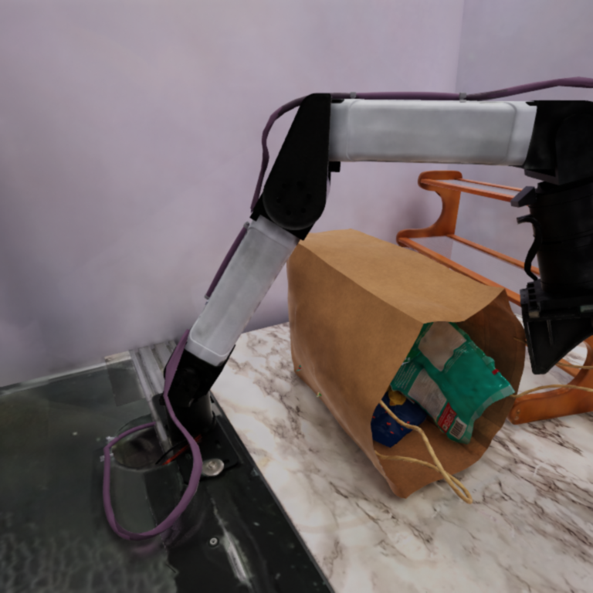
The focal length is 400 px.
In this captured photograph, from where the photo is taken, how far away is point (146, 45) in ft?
2.116

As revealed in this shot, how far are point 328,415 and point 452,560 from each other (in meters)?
0.246

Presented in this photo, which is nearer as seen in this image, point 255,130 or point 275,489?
point 275,489

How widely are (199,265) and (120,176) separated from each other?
0.215m

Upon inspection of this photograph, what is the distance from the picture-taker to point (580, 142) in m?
0.345

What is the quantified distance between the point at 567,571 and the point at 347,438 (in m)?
0.264

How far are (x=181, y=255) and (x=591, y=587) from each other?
2.417 feet

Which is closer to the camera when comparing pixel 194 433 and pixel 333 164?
pixel 333 164

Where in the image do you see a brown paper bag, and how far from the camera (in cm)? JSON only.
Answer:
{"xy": [364, 311], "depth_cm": 44.3}

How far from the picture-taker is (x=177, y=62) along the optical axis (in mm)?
674

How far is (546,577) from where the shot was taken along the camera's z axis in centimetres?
37.9

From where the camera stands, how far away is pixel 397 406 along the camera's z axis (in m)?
0.578

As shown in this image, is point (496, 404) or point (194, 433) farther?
point (194, 433)

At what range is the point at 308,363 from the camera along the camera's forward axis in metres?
0.564

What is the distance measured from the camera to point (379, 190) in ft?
3.165

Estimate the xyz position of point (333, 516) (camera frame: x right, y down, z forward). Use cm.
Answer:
(4.1, 24.4, 44.2)

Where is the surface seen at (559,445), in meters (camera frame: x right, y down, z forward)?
(0.355, 0.201, 0.538)

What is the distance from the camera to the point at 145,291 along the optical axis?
2.534 feet
